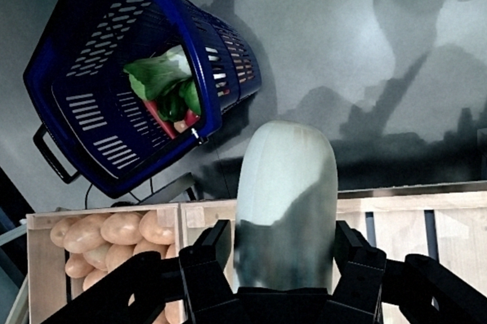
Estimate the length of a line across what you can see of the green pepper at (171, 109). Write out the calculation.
Real span: about 8.7 cm
Endpoints: (171, 91), (171, 121)
Span in the image = 121 - 91 = 30 px
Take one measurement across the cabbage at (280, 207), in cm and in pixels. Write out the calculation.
Real span: about 5.1 cm
Endpoints: (236, 205), (336, 211)
Span in the image = sqrt((336 - 236)^2 + (211 - 205)^2) = 100 px
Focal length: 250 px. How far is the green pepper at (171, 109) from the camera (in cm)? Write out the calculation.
Depth = focal length * real span / span in the image = 250 * 8.7 / 30 = 72.5 cm
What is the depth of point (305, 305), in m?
0.077
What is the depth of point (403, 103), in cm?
62.8
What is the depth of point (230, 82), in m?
0.515
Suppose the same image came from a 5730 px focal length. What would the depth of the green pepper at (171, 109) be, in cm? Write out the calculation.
Depth = focal length * real span / span in the image = 5730 * 8.7 / 30 = 1661.7 cm
